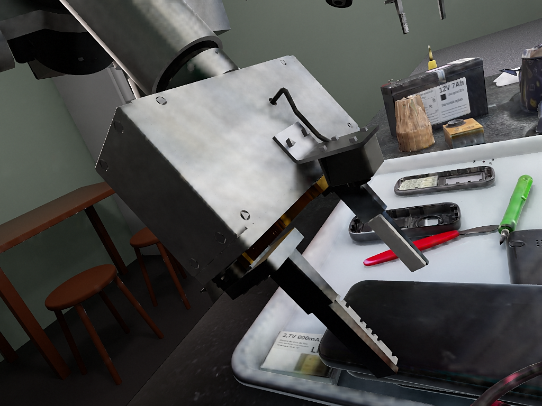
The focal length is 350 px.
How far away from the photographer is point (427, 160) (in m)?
0.468

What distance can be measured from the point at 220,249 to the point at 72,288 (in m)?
1.816

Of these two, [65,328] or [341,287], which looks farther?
[65,328]

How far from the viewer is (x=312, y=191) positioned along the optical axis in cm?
18.8

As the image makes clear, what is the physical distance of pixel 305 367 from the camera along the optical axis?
0.220 m

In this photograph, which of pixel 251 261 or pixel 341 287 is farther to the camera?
pixel 341 287

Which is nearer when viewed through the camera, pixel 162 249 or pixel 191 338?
pixel 191 338

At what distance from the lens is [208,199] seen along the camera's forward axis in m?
0.132

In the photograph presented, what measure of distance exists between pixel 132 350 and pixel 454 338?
2.009m

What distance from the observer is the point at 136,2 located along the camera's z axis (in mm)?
175

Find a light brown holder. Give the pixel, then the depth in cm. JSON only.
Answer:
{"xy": [411, 114], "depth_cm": 53.9}

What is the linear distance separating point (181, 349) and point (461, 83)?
1.937 ft

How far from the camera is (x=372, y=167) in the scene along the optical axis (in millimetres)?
161

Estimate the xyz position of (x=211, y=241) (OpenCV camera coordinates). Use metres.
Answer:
(-0.024, 0.015, 0.140)

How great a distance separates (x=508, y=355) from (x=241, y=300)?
0.220 meters

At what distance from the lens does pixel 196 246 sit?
0.147 m

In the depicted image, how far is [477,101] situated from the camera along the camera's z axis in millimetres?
599

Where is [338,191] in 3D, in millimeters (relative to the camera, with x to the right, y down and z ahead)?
(45, -8, 235)
